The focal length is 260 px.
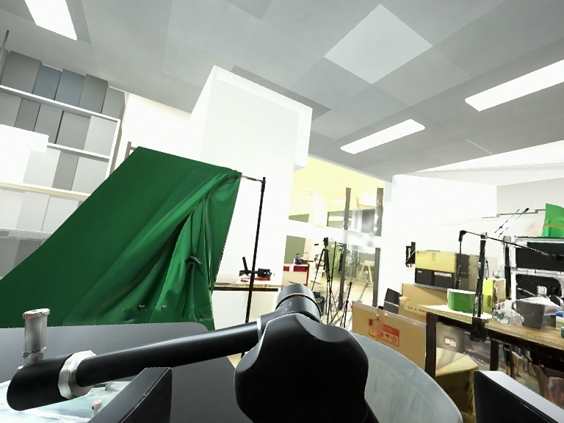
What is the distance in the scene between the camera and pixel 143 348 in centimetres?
19.7

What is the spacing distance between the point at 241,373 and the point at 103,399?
0.412 metres

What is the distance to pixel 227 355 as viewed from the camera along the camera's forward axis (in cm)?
19.3

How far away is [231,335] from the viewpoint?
0.192m

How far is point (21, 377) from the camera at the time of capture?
0.190 meters

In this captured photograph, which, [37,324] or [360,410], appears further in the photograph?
[37,324]

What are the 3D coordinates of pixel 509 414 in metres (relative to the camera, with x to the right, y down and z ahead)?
(0.054, 0.048, 0.062)

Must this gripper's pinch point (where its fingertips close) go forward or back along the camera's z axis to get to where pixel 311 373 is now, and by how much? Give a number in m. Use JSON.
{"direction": "forward", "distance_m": 0.043}

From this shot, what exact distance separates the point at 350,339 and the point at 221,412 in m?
0.416

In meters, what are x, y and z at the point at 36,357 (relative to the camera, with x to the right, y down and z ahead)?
(-0.190, 0.113, 0.201)

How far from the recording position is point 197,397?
1.499 ft

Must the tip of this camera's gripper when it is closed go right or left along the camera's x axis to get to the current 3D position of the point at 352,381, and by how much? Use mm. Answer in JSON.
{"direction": "right", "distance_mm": 25}

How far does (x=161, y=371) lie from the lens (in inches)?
2.76

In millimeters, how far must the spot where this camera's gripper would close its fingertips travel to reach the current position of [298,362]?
47

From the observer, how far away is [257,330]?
190mm

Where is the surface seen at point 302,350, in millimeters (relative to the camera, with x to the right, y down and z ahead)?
(10, 70, 129)

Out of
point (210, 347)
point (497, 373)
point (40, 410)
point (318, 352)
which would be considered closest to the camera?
point (497, 373)

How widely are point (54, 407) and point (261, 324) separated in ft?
1.297

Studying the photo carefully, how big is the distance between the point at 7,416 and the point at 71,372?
292mm

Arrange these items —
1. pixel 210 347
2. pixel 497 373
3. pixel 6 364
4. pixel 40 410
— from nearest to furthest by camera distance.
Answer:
1. pixel 497 373
2. pixel 210 347
3. pixel 40 410
4. pixel 6 364

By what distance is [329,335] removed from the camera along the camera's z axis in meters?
0.136

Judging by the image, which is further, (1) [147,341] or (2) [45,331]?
(1) [147,341]

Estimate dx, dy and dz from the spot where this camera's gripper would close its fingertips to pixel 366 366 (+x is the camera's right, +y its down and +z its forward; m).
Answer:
(0.032, 0.023, 0.045)

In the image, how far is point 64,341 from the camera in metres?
0.611

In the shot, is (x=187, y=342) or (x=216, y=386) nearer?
(x=187, y=342)

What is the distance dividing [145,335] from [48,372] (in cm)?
59.7
